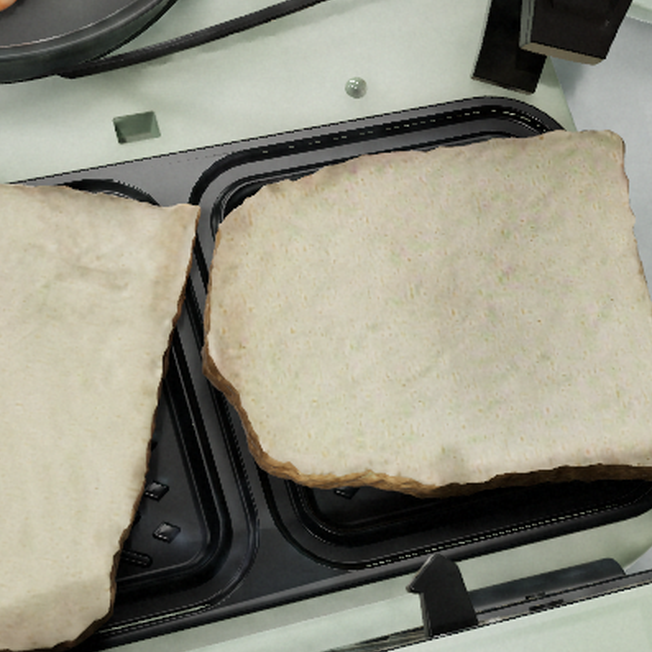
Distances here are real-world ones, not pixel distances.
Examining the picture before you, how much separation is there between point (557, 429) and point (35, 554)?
0.480 feet

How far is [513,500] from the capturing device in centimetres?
47.4

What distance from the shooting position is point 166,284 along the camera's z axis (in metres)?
0.464

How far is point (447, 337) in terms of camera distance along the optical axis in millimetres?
475

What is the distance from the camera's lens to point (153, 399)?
45.3 centimetres

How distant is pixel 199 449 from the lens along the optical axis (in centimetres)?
46.5

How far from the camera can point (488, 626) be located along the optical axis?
0.272 metres

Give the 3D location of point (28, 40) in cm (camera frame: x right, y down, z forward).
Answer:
(-9.0, -8.7, 51.4)

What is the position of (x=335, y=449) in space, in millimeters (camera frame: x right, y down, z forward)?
(3, 33, 457)

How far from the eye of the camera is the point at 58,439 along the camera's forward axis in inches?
17.45

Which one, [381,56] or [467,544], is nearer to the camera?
[467,544]

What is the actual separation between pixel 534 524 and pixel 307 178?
116 mm

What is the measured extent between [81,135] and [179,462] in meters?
0.102

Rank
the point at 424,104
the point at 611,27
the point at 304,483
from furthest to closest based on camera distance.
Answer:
the point at 424,104 → the point at 304,483 → the point at 611,27

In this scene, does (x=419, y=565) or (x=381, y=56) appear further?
(x=381, y=56)

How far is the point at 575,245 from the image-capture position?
1.612 feet

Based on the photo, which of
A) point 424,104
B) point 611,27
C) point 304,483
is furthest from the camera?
point 424,104

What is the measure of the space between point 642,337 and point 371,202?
0.085 metres

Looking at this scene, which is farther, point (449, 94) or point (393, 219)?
point (449, 94)

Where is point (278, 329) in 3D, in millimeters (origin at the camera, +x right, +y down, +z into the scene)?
(-13, 1, 465)

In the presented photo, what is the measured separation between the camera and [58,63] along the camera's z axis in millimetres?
499

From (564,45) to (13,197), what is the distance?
0.158 meters

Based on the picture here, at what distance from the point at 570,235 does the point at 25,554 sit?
181 millimetres
